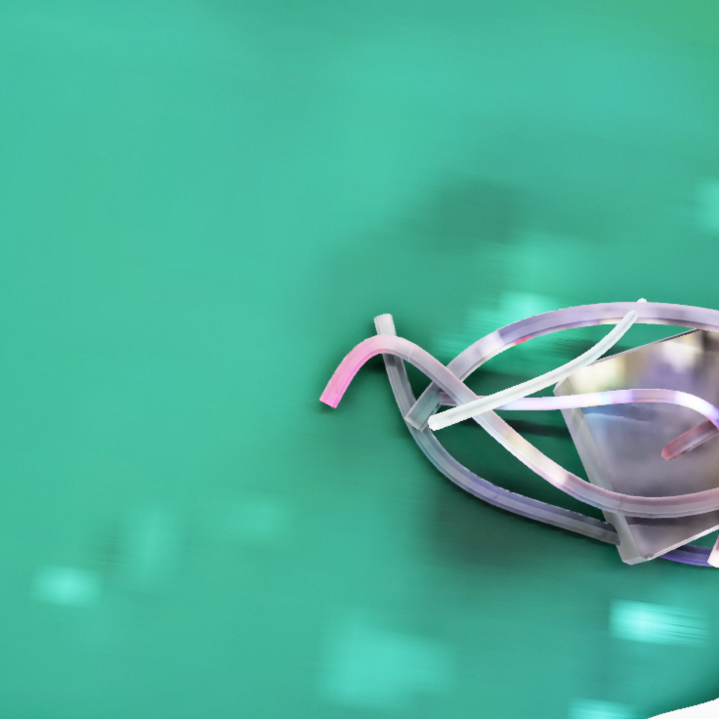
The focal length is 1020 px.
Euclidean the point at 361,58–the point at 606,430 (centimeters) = 16
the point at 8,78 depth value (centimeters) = 36
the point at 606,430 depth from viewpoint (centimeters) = 31
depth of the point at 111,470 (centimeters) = 32
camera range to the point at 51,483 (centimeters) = 32
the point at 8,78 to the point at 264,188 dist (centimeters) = 10
